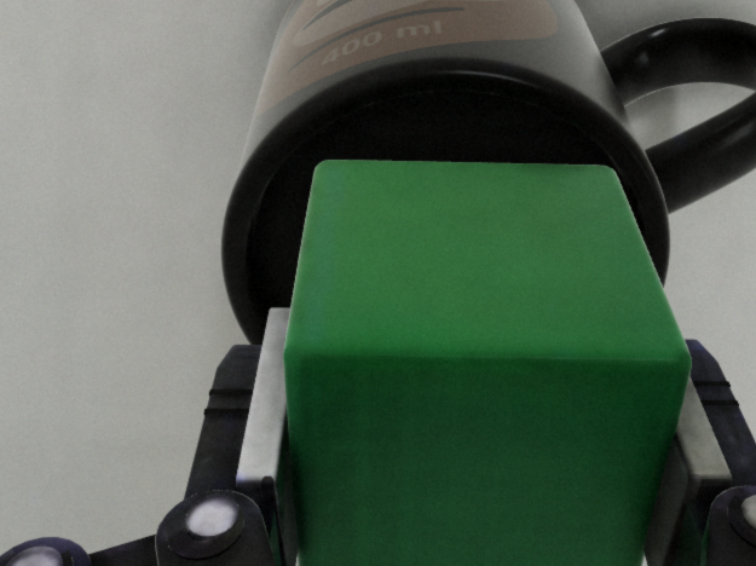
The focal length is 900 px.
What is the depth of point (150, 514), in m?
0.340
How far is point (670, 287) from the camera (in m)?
0.287
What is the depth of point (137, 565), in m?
0.103
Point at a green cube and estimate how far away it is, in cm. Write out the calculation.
Location: (542, 425)
Edge pixels: (283, 362), (691, 362)
Size in the image = 691 - 283 = 408 px
Real size ~ 4.9 cm
Distance = focal length * real size / size in the image = 900 * 4.9 / 408 = 10.8 cm
